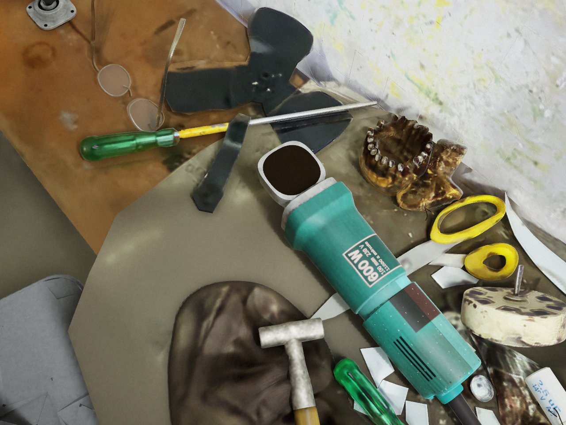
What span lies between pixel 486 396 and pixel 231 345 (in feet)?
0.84

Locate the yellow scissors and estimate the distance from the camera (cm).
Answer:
[475,266], 58.7 cm

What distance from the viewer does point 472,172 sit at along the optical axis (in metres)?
0.65

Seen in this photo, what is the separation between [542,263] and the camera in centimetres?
60.1

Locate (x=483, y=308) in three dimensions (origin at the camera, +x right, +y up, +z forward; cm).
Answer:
(18.4, -8.8, 49.4)

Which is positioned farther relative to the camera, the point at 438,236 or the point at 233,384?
the point at 438,236

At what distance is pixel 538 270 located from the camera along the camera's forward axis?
0.60 m

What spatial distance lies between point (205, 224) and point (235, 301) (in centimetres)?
10.1

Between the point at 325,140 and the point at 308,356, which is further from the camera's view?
the point at 325,140

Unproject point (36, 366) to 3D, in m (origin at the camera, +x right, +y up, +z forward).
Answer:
(-0.336, -0.211, 0.737)

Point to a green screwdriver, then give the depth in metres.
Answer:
(101, 147), 0.621 metres

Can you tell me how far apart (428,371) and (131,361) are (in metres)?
0.29

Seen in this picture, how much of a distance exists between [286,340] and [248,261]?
110 millimetres

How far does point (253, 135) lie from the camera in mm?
667

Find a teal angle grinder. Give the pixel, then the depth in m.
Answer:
[334, 246], 0.527 m

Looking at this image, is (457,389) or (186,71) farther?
(186,71)

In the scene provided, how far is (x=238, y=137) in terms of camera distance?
64.0cm

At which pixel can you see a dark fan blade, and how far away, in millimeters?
[267, 83], 700 millimeters

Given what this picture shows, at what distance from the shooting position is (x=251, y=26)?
73.7 centimetres

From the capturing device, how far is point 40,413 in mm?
713

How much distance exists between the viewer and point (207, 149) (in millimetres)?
655
